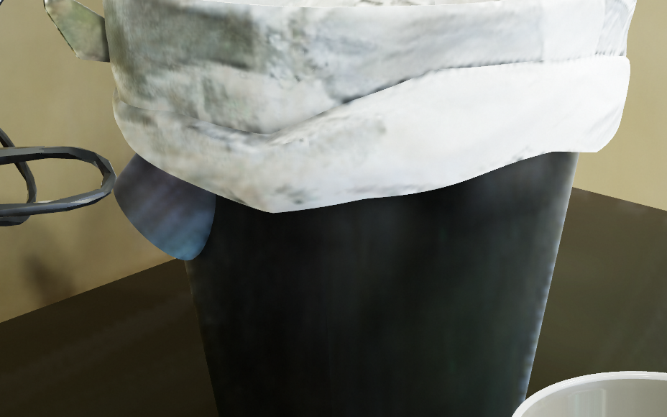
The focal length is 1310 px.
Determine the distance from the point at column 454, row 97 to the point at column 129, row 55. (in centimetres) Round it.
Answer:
around 17 cm
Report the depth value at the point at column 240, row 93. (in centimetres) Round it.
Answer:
around 59 cm
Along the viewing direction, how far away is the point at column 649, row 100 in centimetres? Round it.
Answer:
around 157 cm
